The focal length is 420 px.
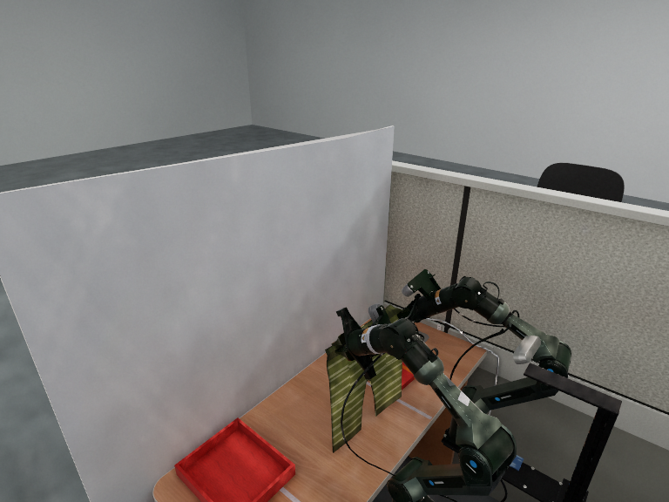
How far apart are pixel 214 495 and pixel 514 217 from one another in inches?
45.99

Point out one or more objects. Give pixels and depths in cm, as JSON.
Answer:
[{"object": "box", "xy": [212, 473], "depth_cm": 111.6}]

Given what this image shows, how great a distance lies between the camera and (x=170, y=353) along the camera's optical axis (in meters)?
1.020

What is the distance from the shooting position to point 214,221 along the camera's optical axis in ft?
3.306

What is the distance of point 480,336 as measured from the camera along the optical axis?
1.586 meters

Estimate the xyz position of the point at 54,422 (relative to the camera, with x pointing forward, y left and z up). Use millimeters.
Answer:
(2188, 1446, -884)

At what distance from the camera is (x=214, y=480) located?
109.9 centimetres

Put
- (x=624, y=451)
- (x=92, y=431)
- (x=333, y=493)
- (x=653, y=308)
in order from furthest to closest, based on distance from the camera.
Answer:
(x=624, y=451) → (x=653, y=308) → (x=333, y=493) → (x=92, y=431)

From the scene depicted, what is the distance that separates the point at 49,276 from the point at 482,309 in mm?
903

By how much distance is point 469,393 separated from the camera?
3.828ft

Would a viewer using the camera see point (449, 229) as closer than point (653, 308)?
No

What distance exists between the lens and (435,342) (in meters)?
1.609

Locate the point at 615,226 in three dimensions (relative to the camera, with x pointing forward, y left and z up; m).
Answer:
(1.185, -0.785, 0.069)

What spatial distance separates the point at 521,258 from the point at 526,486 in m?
0.662

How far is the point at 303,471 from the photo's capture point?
1.129m

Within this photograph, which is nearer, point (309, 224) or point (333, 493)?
point (333, 493)

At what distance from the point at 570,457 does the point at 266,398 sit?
3.653ft

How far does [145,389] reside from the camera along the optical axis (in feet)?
3.267
